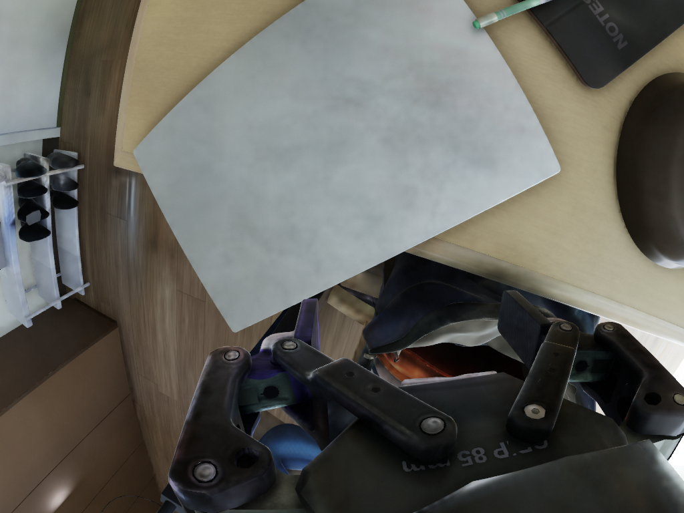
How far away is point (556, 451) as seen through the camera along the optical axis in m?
0.060

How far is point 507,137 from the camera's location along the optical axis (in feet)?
0.773

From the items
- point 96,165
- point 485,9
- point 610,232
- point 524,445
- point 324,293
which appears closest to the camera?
point 524,445

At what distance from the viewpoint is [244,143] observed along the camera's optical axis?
11.37 inches

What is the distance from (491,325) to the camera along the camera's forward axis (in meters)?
0.286

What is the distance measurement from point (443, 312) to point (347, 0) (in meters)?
0.273

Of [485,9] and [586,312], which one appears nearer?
[485,9]

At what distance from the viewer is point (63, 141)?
1.299m

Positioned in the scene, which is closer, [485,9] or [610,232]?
[485,9]

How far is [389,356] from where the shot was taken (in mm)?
347

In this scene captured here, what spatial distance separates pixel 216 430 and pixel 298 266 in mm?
241

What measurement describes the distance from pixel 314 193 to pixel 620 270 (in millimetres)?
304

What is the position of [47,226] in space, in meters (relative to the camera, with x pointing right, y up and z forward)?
(-1.343, 0.139, 1.196)

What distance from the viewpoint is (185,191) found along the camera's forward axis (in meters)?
0.318

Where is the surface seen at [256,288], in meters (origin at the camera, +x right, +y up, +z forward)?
(-0.082, -0.030, 0.328)

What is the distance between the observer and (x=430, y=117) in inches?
9.71

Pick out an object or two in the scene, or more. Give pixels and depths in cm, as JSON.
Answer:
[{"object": "light green pen", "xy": [487, 21], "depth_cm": 20.7}, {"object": "silver laptop", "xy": [270, 199], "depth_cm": 29.8}]

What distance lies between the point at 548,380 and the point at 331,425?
6.1cm
